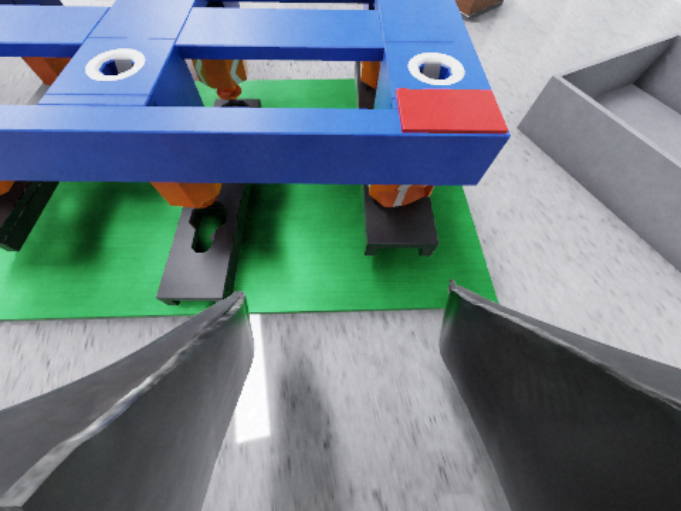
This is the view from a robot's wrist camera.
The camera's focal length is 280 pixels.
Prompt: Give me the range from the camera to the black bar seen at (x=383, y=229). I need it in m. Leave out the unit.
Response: 0.113

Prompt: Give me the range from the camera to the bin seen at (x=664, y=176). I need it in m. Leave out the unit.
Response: 0.135

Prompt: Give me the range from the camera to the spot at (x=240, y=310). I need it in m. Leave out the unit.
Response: 0.069

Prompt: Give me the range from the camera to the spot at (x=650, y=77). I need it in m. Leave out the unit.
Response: 0.198

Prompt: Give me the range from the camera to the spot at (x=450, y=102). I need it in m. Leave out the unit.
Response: 0.068

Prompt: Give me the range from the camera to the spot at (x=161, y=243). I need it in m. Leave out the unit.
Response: 0.137

